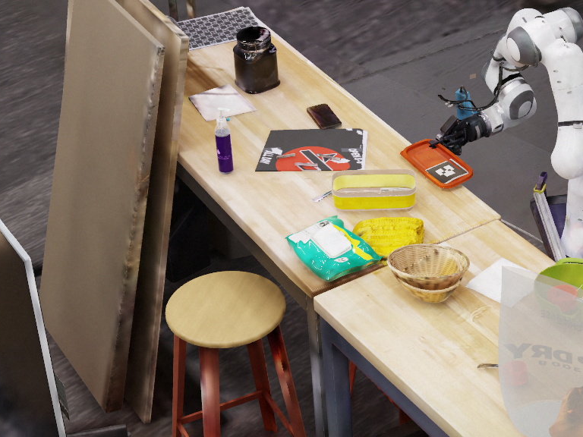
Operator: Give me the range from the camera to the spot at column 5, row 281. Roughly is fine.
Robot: 11 ft
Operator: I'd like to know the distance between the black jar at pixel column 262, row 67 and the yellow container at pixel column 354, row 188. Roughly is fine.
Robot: 2 ft
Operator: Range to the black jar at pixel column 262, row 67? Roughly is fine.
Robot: 16 ft
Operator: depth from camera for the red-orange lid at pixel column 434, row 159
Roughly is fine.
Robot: 15 ft
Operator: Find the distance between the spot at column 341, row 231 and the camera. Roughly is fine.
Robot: 14 ft
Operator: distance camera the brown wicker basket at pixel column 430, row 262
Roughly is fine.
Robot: 13 ft
